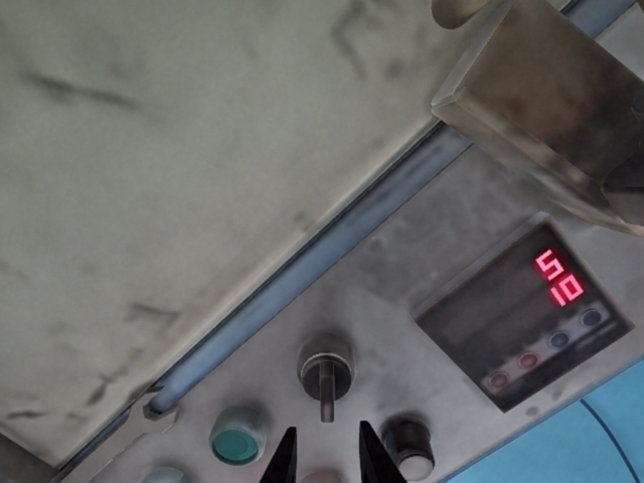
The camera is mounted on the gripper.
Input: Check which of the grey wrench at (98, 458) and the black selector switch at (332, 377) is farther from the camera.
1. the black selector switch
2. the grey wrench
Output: 2
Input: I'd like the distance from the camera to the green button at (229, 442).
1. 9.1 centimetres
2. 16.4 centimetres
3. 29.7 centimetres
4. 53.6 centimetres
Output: 2
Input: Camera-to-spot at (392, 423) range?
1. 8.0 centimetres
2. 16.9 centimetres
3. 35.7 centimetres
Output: 2
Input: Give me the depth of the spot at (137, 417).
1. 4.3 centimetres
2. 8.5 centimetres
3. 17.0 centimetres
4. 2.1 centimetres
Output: 3
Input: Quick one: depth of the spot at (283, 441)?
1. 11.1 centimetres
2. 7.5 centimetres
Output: 1
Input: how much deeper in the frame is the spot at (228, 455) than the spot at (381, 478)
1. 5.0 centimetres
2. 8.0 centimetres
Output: 2
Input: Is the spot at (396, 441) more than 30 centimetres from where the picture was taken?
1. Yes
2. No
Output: 2
